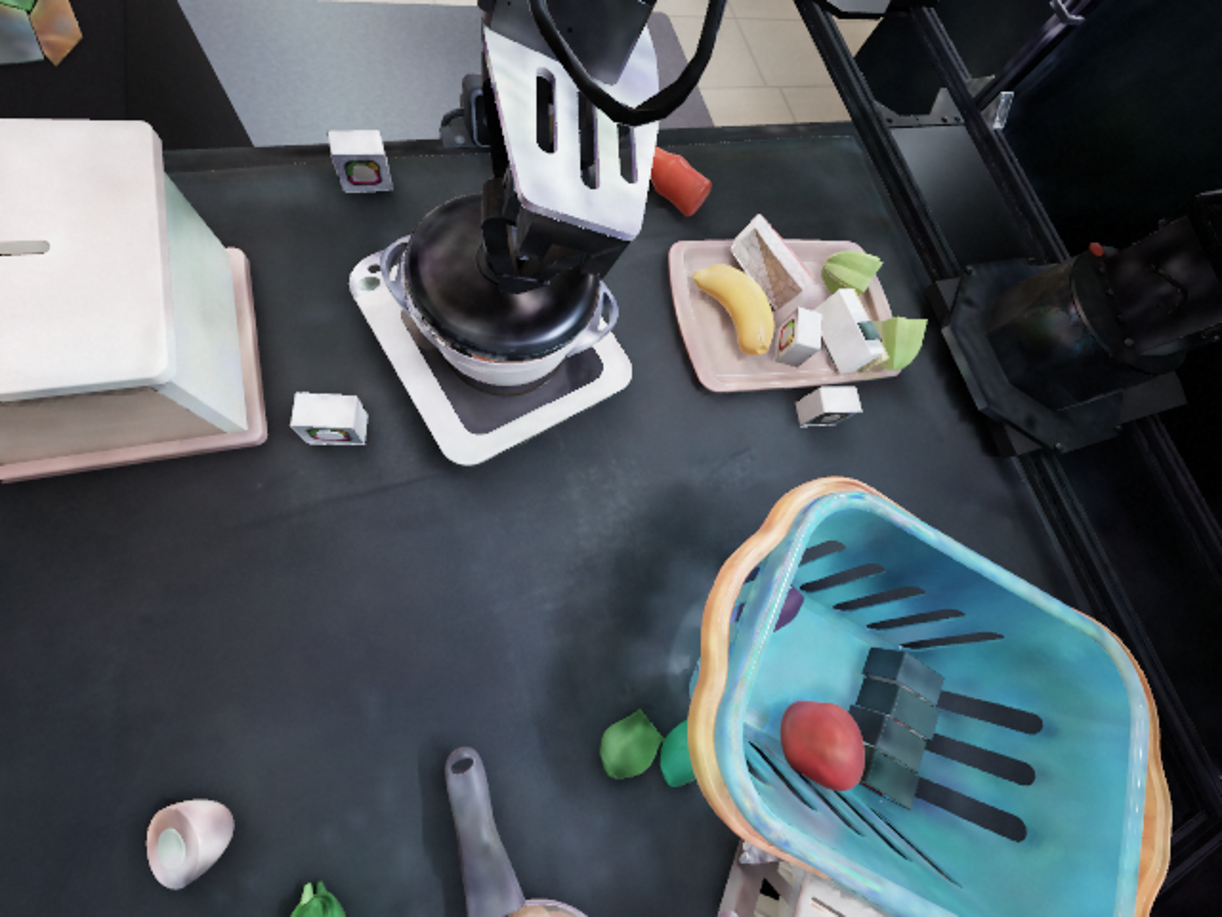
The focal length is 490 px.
Operator: How far does the camera sit from the teal basket seen at (741, 673)? Answer in a sentence.
Robot: It's about 24cm away.
Operator: How wide is the red tomato toy seen at (829, 744) from the gripper's point of view? Answer in a sentence.
Robot: I'd put it at 5cm.
Operator: What's the camera's distance to the red tomato toy seen at (829, 744)? Tell me briefly.
Robot: Approximately 32cm.
Operator: Please tell me the depth of the toy pan seen at (487, 862) as seen from the camera. Tell me briefly.
Robot: About 26cm from the camera.
